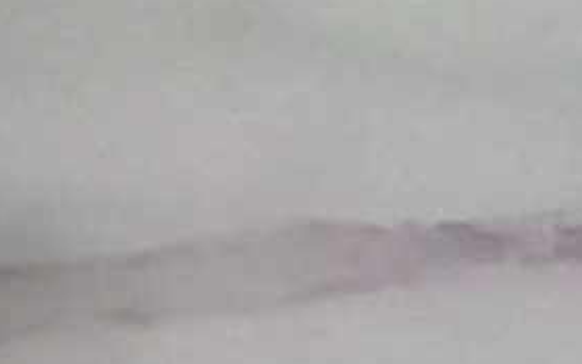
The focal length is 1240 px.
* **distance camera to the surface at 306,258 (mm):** 413
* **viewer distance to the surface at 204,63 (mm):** 462
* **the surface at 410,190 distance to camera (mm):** 432
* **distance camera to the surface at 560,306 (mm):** 406
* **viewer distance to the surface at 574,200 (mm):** 432
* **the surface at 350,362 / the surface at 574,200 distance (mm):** 104
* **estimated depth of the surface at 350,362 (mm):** 391
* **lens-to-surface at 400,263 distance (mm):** 414
